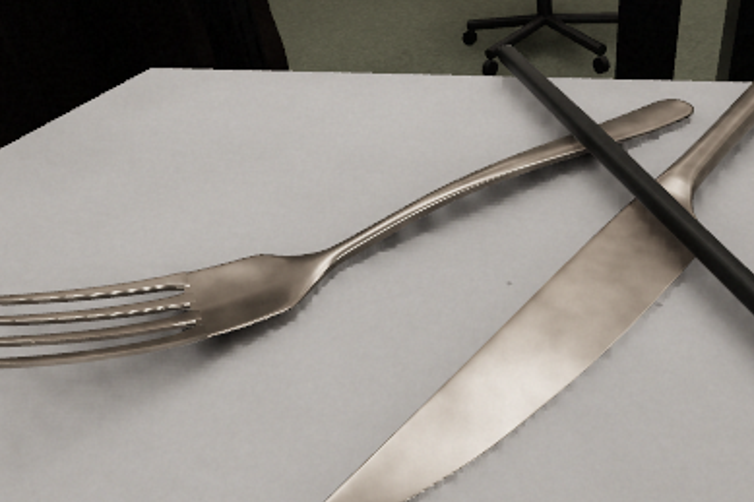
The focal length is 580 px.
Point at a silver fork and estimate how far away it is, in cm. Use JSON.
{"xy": [243, 283], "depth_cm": 13.7}
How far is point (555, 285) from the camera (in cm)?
12.5
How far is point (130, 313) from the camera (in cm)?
12.4
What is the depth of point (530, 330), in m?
0.116
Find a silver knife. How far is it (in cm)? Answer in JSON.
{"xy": [408, 468], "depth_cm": 9.5}
